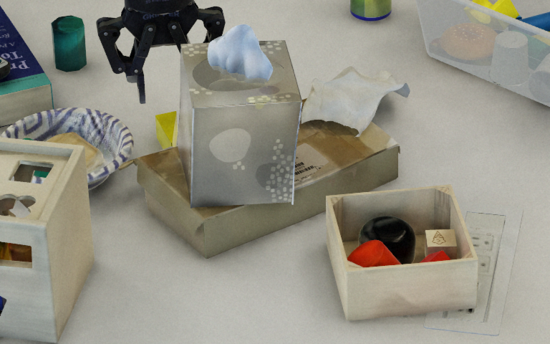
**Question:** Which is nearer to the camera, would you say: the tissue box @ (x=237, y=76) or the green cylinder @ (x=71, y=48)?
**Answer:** the tissue box

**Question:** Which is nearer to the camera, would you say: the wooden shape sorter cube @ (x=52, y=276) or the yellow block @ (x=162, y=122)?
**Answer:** the wooden shape sorter cube

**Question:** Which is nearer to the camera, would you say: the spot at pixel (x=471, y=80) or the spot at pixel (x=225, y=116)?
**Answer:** the spot at pixel (x=225, y=116)

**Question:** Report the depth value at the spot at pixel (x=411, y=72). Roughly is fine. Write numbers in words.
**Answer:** eight feet

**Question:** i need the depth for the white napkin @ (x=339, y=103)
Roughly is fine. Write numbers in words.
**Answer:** seven feet

